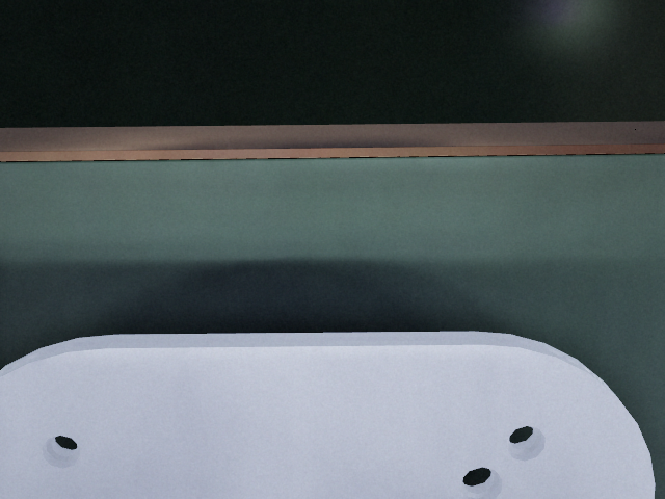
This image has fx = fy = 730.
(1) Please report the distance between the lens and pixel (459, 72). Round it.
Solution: Approx. 34 in.
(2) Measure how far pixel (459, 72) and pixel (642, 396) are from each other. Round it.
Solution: Approx. 31 in.
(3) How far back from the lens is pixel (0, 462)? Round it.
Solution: Approx. 3 in.
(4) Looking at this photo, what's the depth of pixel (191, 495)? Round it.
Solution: Approx. 3 in.
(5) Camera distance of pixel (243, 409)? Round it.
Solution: Approx. 3 in.
